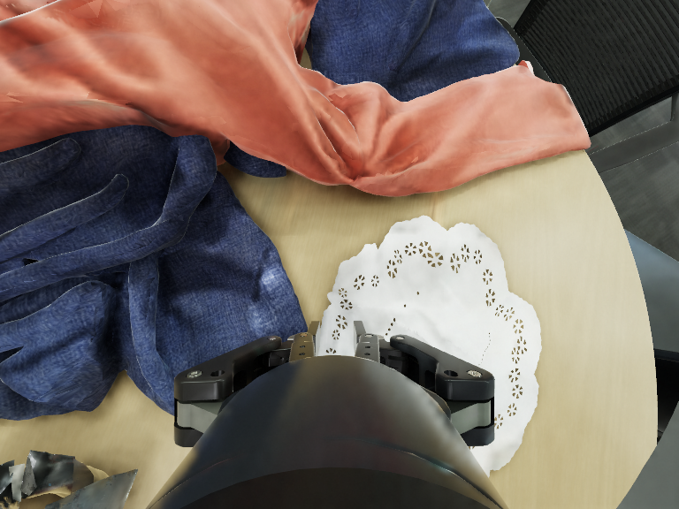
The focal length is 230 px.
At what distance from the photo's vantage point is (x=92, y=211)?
0.167 meters

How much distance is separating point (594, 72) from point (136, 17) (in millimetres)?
885

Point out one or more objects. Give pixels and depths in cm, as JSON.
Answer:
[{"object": "white scalloped paper placemat", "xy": [432, 313], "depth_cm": 21.4}]

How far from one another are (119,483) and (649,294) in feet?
3.159

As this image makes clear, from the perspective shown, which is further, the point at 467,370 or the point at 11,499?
the point at 11,499

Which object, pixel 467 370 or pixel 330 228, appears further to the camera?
pixel 330 228

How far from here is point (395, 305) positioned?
0.212 metres

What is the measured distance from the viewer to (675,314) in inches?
21.33

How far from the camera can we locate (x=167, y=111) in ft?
0.488

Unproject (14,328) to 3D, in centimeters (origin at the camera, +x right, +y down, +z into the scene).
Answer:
(-22.7, 5.2, 16.3)

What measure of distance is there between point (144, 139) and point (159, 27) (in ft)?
0.246

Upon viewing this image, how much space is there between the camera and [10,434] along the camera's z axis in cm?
18.6

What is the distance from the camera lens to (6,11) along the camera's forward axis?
6.21 inches

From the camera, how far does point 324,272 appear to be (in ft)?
0.764

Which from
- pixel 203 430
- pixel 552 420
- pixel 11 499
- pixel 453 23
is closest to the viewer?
pixel 203 430

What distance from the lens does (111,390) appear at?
0.198m

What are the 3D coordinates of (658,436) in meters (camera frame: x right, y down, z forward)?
(0.798, 0.457, 0.582)

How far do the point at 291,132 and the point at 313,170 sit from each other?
1.29 inches
